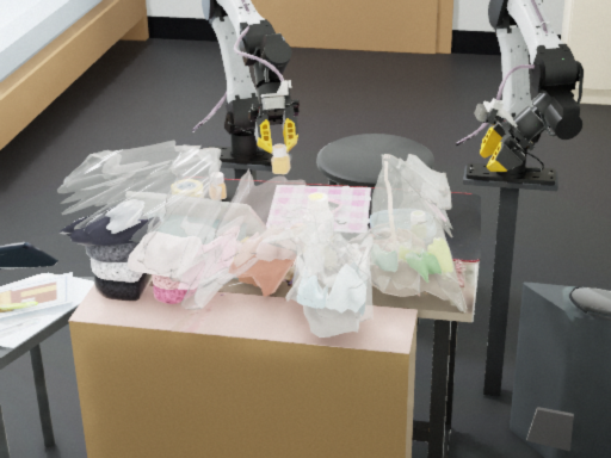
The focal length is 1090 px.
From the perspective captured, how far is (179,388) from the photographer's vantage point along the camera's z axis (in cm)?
200.1

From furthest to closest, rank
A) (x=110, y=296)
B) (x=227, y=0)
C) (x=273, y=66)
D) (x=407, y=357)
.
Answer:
(x=227, y=0) > (x=273, y=66) > (x=110, y=296) > (x=407, y=357)

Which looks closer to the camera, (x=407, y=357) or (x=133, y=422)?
(x=407, y=357)

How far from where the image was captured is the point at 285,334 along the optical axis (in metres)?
1.925

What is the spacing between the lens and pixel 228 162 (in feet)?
8.383

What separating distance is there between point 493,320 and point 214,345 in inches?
36.58

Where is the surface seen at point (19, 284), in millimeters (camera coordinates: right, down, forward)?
(-625, 121, 2378)

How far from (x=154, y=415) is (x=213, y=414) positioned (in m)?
0.116

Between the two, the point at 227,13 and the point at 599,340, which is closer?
the point at 599,340

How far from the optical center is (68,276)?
2400 millimetres

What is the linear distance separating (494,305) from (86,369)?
1049mm

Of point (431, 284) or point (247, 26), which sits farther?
point (247, 26)

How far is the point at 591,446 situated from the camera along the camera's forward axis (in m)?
2.450

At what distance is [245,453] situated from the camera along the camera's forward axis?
2045 millimetres

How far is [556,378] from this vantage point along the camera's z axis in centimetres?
241.4

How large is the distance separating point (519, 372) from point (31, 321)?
43.65 inches

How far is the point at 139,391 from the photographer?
2023 millimetres

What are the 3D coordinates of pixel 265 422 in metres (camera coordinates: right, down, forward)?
(-0.073, 0.357, 2.001)

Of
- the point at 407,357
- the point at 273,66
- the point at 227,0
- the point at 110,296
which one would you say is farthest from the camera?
the point at 227,0

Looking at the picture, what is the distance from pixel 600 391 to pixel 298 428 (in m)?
0.762

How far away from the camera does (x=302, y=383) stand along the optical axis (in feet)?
6.372

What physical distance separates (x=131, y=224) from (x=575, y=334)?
3.231 feet

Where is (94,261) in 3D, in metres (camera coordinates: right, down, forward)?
(-0.393, 0.061, 2.029)
